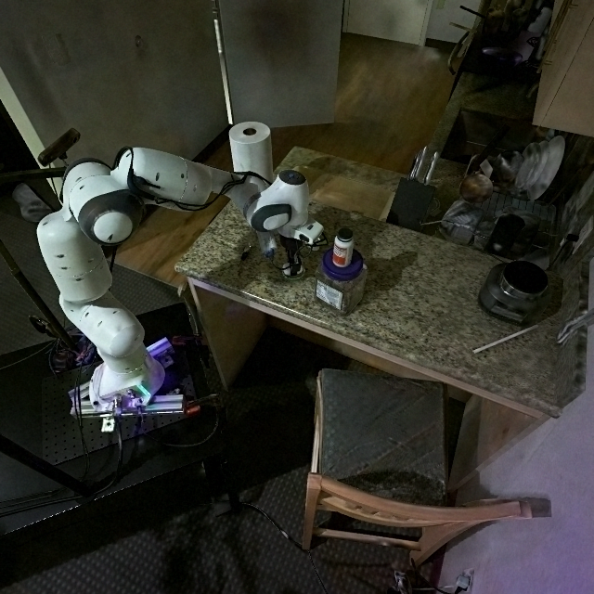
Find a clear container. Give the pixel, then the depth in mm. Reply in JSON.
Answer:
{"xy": [351, 291], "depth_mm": 1136}

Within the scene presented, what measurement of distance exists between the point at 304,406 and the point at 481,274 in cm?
111.9

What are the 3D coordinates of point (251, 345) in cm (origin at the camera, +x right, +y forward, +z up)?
(-24.8, 221.3, -26.3)

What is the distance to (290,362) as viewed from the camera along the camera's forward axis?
222.3 centimetres

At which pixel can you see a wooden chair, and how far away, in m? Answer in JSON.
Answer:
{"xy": [399, 445], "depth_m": 1.310}

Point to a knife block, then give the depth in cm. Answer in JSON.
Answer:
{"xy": [411, 201], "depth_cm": 147.9}

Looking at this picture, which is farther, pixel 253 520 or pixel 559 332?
pixel 253 520

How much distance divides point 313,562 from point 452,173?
5.783 ft

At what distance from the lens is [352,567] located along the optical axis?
165.8cm

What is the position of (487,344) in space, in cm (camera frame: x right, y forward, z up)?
(54.2, 116.5, -13.6)

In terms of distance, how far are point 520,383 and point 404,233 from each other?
2.017 feet

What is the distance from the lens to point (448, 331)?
3.928 feet

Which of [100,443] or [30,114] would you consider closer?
[100,443]

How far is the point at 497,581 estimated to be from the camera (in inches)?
42.17

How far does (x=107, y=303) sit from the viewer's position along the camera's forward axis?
982 millimetres

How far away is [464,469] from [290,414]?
2.682 ft

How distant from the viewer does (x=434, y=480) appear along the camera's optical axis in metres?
1.27

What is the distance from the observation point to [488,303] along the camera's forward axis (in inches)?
47.77

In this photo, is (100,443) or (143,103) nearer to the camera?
(100,443)

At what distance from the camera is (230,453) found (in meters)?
1.93
